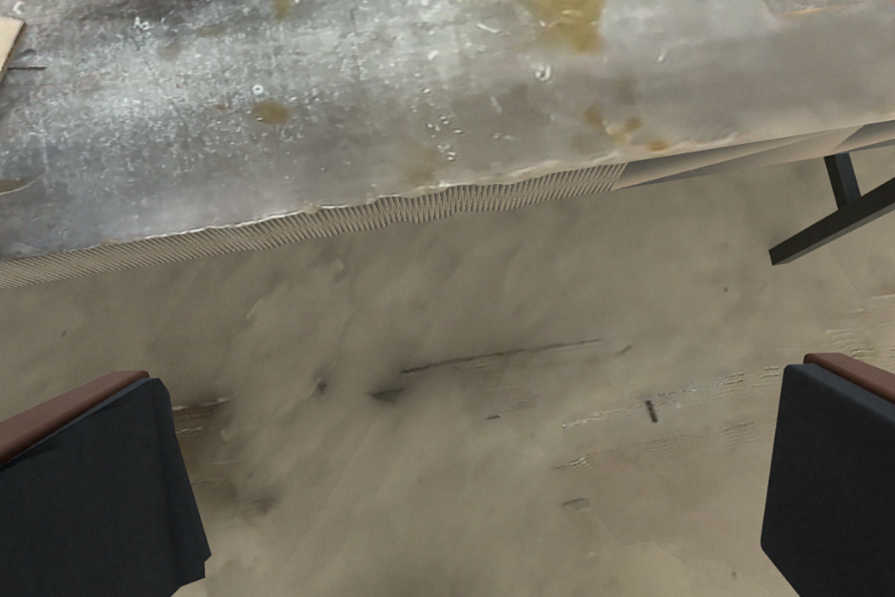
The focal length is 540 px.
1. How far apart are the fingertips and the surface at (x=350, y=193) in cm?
27.6 centimeters
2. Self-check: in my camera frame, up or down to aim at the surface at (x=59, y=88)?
up
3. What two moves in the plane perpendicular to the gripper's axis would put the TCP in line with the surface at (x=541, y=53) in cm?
4.1 centimeters to the right; 11.2 centimeters up
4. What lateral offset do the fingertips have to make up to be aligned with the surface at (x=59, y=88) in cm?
24.7 centimeters to the left
